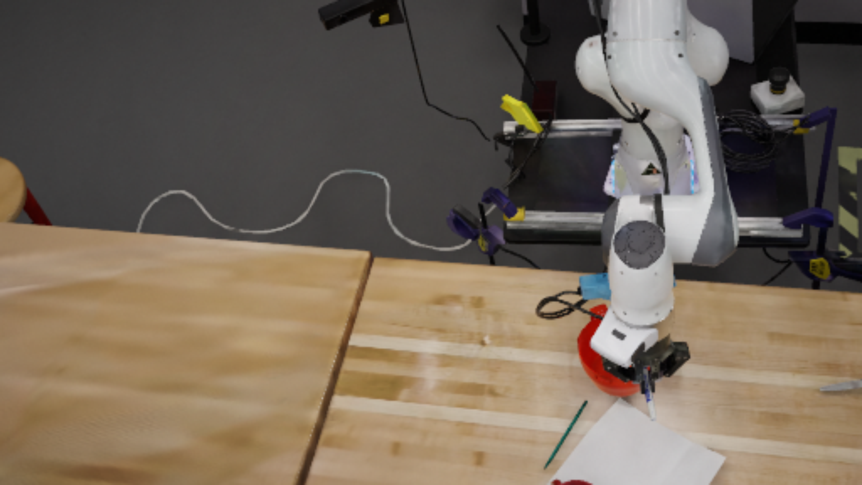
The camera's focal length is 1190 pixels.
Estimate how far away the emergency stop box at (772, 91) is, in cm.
230.9
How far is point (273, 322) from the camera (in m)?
2.184
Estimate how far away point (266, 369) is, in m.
2.117
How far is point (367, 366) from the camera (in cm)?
209.0
